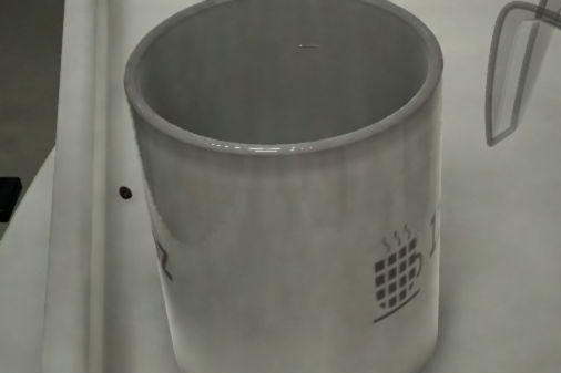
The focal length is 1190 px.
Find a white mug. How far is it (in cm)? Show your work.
Location: (295, 291)
Edges: (148, 213), (440, 213)
Apparent size = 440 − 148 = 292 px
True size ≈ 7.7 cm
Distance = focal length × true size ÷ apparent size = 1190 × 7.7 ÷ 292 = 31.4 cm
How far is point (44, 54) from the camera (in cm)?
192.8
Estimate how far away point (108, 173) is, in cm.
42.4
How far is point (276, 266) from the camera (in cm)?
29.7
